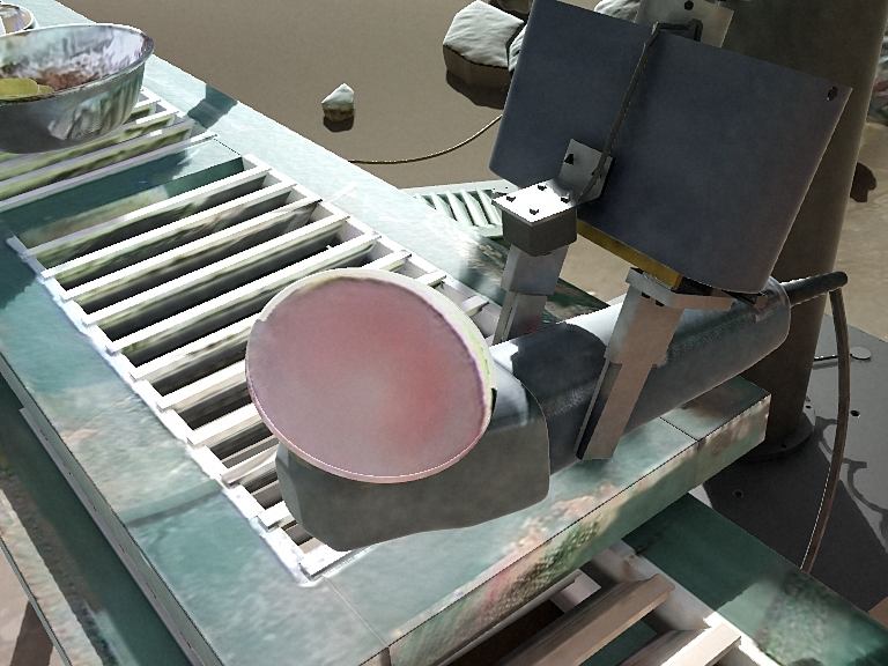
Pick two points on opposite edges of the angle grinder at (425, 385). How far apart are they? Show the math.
True size ≈ 10.3 cm
Edges: (405, 536), (439, 291)
Size in pixels = √((439 - 405)² + (536 - 291)²) = 247 px
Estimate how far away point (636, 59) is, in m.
0.395
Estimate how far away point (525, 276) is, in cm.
47.1
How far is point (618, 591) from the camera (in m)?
0.527
